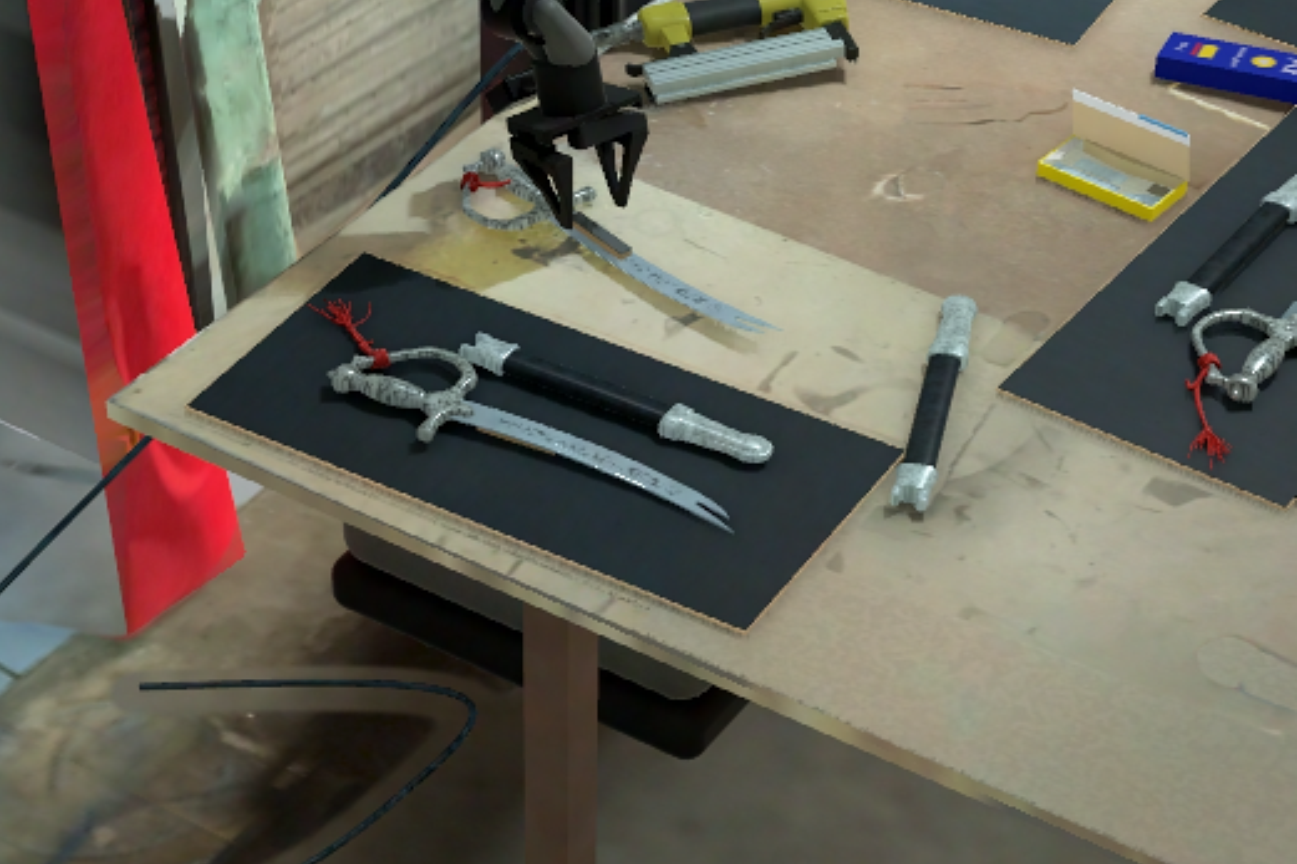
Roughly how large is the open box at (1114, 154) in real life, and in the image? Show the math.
Physical span: about 11.6 cm
Opposite edges: (1071, 137), (1187, 185)
Span in the image = sqrt((1187 - 1071)^2 + (185 - 137)^2) = 126 px
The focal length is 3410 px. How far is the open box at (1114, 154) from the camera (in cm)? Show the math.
Depth = focal length * physical span / span in the image = 3410 * 11.6 / 126 = 313.9 cm
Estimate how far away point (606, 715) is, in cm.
366.9
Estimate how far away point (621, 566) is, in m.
2.602
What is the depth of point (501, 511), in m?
2.659
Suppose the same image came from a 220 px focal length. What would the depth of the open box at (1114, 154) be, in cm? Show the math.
Depth = focal length * physical span / span in the image = 220 * 11.6 / 126 = 20.3 cm
